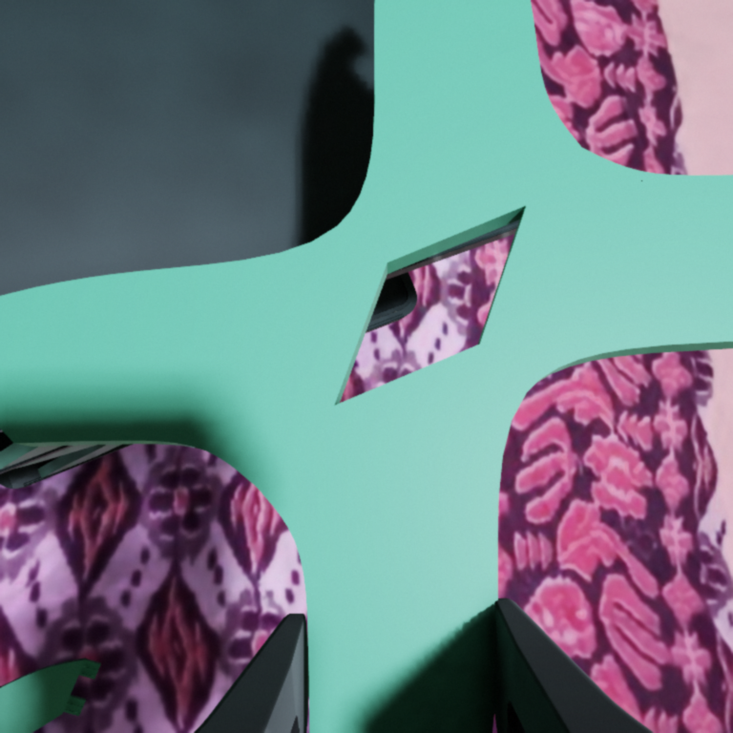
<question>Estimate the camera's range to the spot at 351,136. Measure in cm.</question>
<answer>19.0</answer>
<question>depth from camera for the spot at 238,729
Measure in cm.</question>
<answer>7.4</answer>
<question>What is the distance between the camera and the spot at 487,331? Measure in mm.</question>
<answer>113</answer>
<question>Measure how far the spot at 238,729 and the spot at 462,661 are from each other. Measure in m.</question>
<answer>0.040</answer>
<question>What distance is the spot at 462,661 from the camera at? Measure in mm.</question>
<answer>102</answer>
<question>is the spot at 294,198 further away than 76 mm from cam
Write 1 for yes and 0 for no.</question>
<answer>1</answer>
